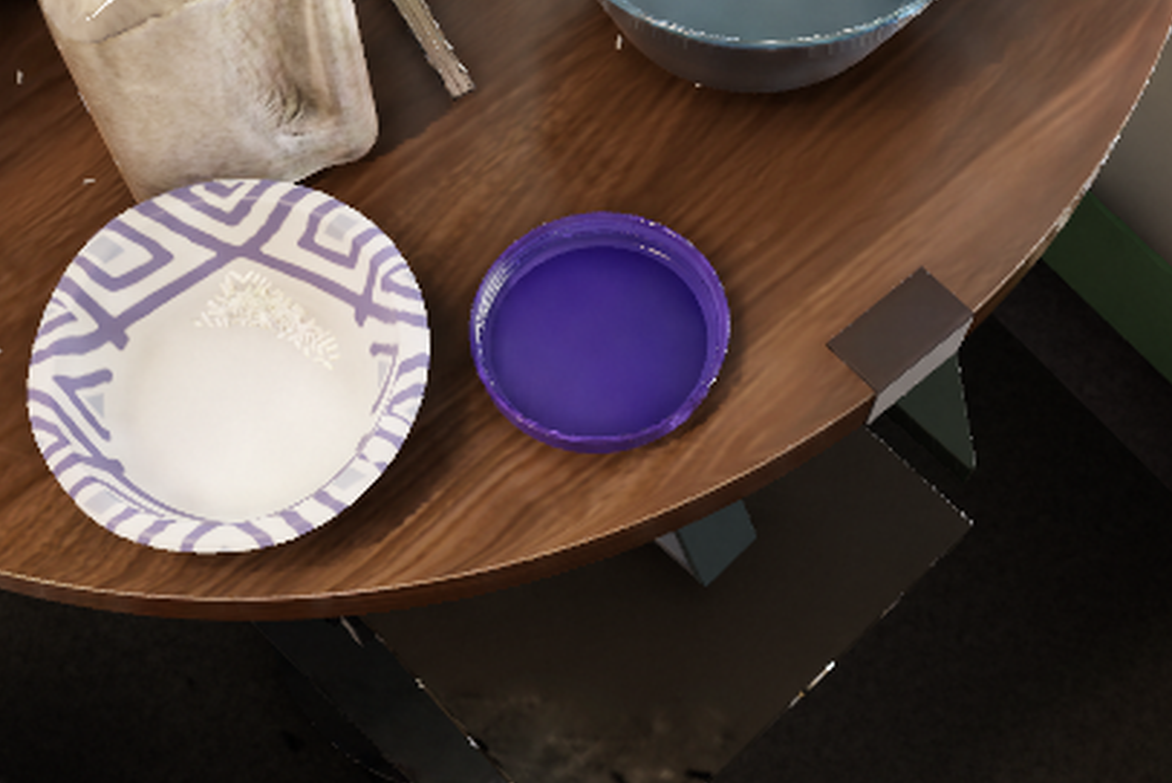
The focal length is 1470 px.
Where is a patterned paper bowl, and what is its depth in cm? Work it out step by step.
Pixel: (264, 359)
Opposite edges: (29, 365), (427, 365)
Size in the image = 427 − 29 = 398 px
Real size ≈ 14.6 cm
Distance = focal length × real size / size in the image = 1470 × 14.6 / 398 = 53.9 cm
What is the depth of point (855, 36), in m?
0.506
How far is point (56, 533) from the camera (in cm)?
55.4
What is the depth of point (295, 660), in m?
1.331
